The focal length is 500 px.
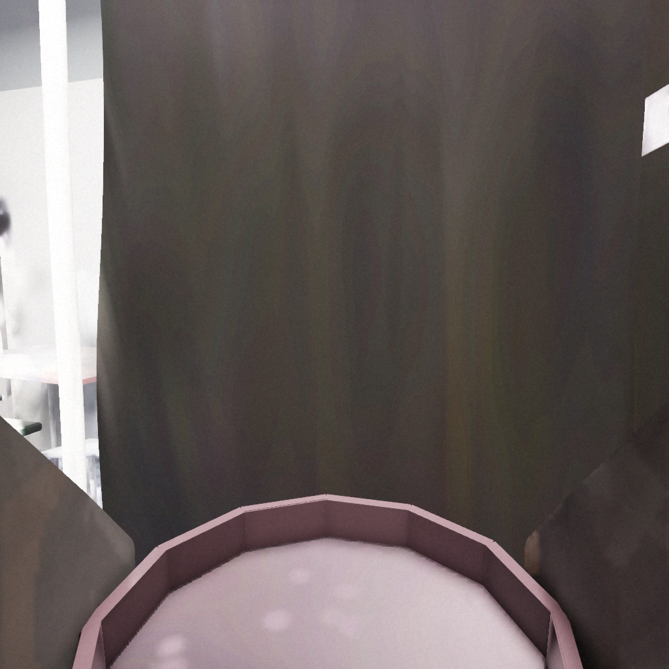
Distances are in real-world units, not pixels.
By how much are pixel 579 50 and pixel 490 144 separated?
104mm

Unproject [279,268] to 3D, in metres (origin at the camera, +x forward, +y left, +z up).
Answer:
(0.585, 0.063, 0.077)

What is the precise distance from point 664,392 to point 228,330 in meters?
0.492

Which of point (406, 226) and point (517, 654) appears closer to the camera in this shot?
point (517, 654)

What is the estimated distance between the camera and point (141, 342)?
1.995ft

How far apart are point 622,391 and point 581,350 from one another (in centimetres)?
5.0

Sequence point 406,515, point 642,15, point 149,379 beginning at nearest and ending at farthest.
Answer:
point 406,515 → point 642,15 → point 149,379

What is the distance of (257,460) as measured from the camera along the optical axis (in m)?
0.640

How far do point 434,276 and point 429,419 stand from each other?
0.521 feet

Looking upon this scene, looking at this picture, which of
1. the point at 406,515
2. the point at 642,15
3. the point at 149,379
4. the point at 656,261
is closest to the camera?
the point at 406,515

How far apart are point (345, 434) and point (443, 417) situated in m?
0.118

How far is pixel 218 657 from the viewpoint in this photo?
0.066 meters

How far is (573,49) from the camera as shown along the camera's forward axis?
0.455 m

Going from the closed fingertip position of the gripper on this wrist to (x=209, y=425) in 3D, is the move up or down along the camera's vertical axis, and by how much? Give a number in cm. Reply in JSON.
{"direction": "down", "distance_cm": 7.9}

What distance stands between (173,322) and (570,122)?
46.9 centimetres

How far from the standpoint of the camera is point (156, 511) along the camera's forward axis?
669 mm

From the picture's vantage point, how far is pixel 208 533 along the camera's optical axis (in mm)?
82

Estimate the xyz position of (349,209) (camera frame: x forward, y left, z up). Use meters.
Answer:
(0.555, -0.017, 0.138)

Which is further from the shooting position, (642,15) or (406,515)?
(642,15)

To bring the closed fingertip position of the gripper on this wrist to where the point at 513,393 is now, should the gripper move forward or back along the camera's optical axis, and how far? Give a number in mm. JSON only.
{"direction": "forward", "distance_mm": 436}

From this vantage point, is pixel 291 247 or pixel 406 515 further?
pixel 291 247

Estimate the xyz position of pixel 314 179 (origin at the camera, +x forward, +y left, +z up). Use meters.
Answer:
(0.559, 0.022, 0.172)

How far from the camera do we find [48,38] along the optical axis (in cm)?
71.8

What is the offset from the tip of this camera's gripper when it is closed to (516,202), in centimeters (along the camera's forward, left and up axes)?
(41.4, -18.0, 16.5)

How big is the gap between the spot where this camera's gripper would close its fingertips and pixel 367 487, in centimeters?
54.3

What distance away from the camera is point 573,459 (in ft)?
1.636

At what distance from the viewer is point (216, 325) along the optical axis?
60.7 cm
